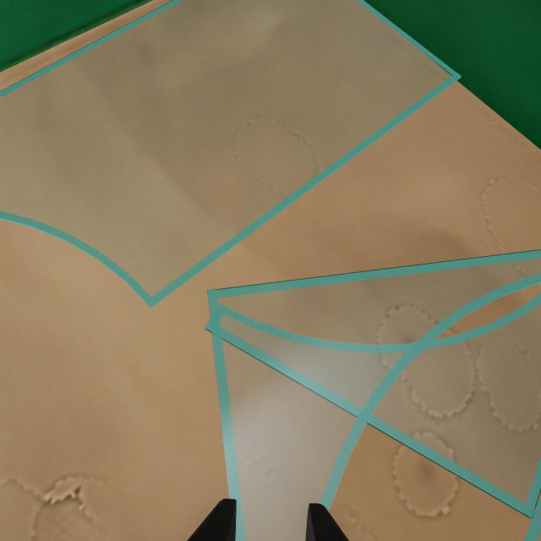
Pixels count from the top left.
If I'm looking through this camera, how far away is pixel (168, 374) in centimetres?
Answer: approx. 13.8 cm
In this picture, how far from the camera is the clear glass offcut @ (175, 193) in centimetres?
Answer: approx. 15.9 cm
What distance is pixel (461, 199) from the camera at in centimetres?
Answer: approx. 16.6 cm
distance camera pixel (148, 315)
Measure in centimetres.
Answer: approx. 14.5 cm
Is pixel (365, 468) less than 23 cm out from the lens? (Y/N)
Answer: Y
